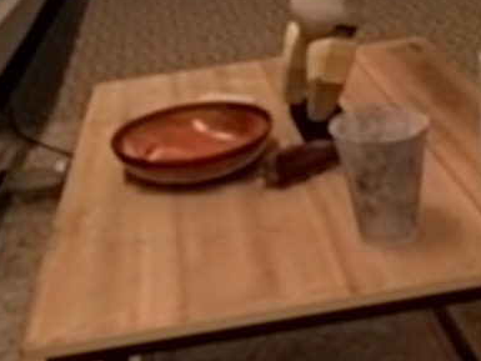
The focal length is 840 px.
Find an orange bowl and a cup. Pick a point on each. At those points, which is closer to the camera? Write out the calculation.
Orange bowl: at (195, 154), depth: about 108.9 cm
Cup: at (386, 168), depth: about 77.5 cm
Comparison: 77.5 < 108.9
Closer: cup
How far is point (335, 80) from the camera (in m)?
0.95
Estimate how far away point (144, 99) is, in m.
1.37
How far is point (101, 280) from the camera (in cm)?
83.0
